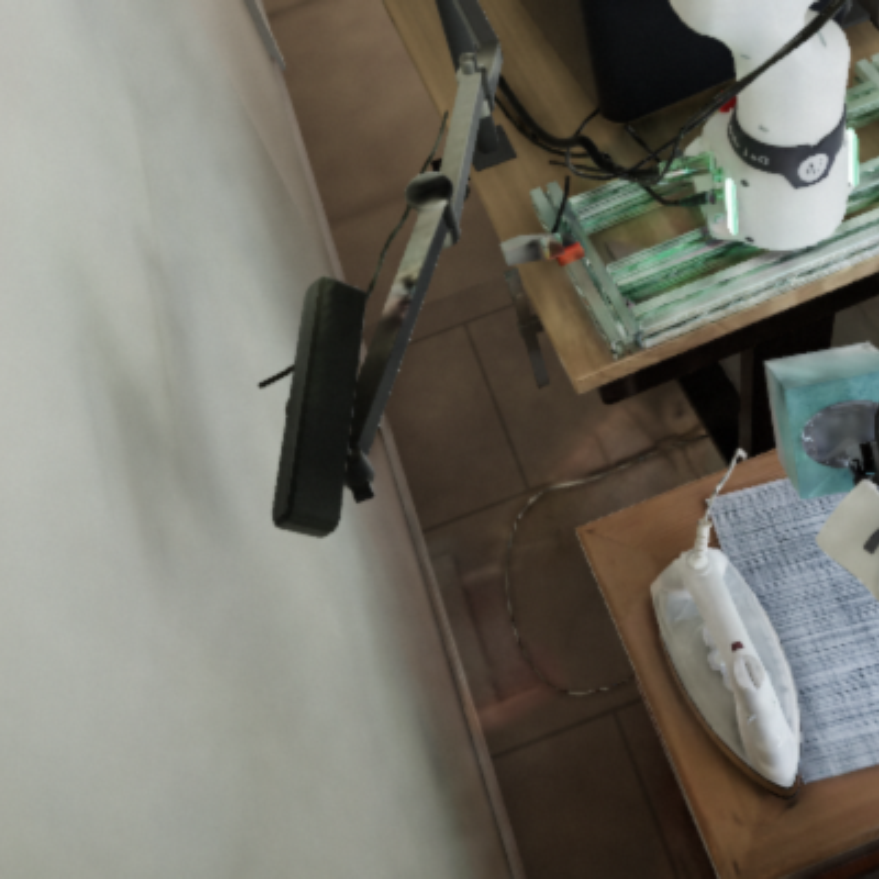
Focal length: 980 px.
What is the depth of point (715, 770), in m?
0.983
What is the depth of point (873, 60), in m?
1.286
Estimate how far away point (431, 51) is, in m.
1.505
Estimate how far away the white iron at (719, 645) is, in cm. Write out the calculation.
Real size ~ 25.0 cm
Opposite edges: (676, 559), (795, 796)
Size in pixels = sqrt((795 - 676)**2 + (796 - 559)**2) = 265 px
Distance from the camera = focal length * real size / size in pixels = 980 * 25.0 / 265 = 92.5 cm
